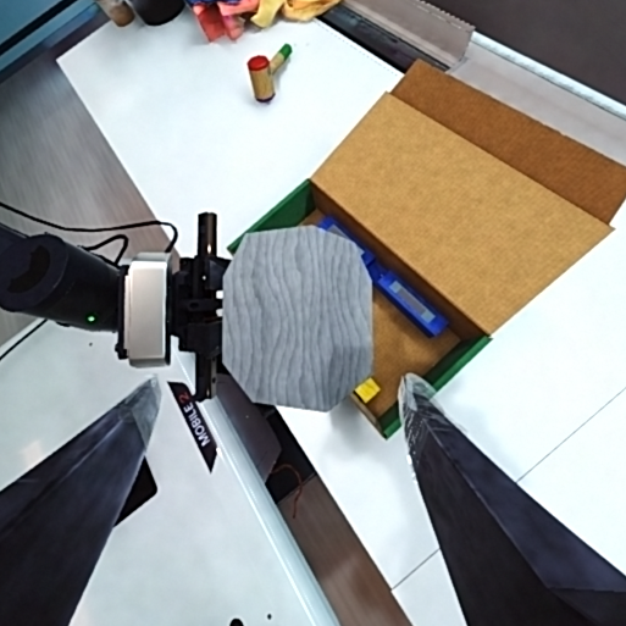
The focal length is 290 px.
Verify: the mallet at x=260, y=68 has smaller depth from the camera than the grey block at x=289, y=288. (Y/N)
N
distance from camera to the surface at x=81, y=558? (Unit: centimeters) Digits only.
8
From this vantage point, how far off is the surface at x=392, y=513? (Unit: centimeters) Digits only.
40
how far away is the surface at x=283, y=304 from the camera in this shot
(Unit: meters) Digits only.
0.14
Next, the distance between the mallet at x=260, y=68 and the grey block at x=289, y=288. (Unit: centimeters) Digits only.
57
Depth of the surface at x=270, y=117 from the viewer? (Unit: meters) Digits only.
0.53
